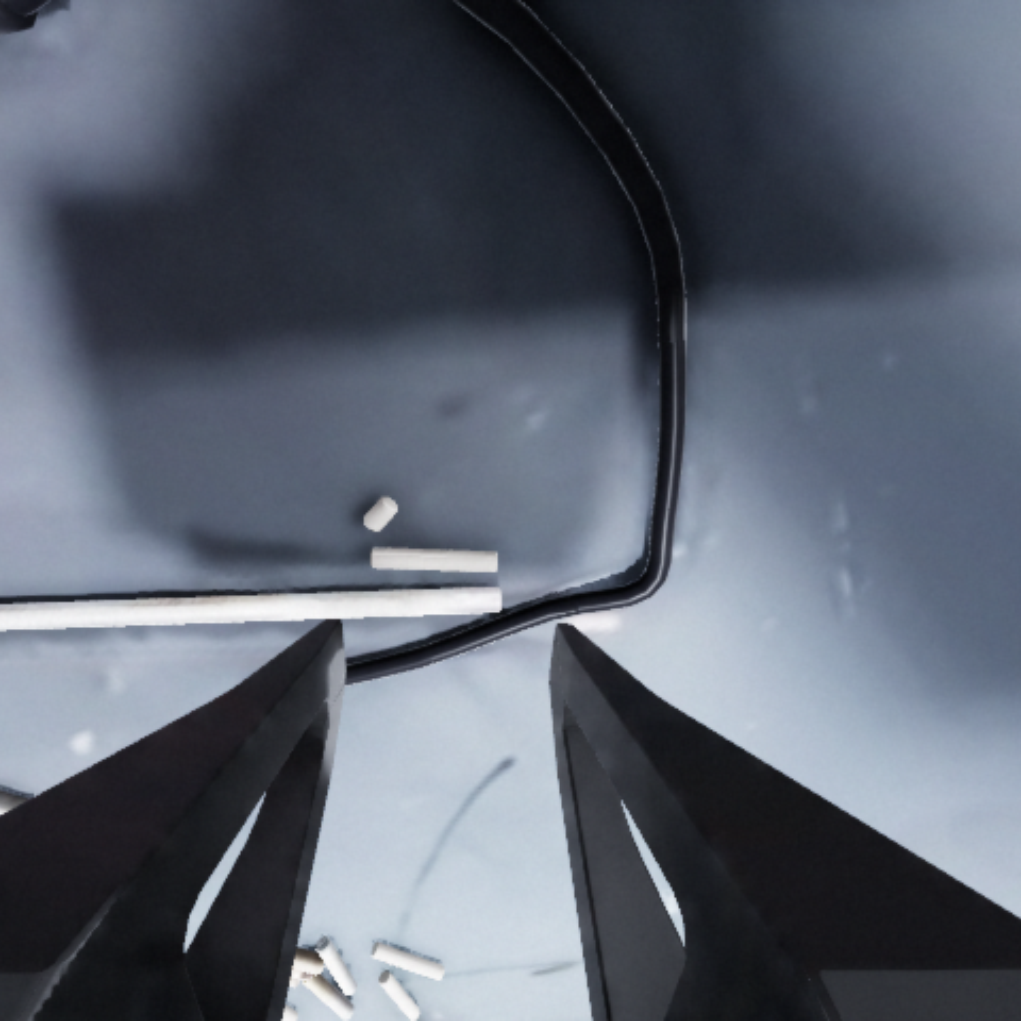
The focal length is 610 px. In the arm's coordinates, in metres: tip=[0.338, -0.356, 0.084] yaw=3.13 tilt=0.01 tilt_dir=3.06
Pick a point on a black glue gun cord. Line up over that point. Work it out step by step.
Black glue gun cord: pixel (509, 13)
Going straight down, the gripper lands at: (450, 563)
Error right in the picture ≈ 0.007 m
Error up in the picture ≈ 0.099 m
Picture right, in the arm's axes = (cos(yaw), sin(yaw)) = (cos(3.13), sin(3.13)) = (-1.000, 0.012)
Picture up, in the arm's axes = (-sin(yaw), cos(yaw)) = (-0.012, -1.000)
Move = error right · picture right + error up · picture up = 0.007 · (-1.000, 0.012) + 0.099 · (-0.012, -1.000) = (-0.008, -0.099) m
Target = tip + move = (0.338, -0.356) + (-0.008, -0.099) = (0.330, -0.455) m
Distance to move = √((-0.008)² + (-0.099)²) = 0.099 m
Lined up before moving (within 0.02 m)? 0.099 ≥ 0.02, so no
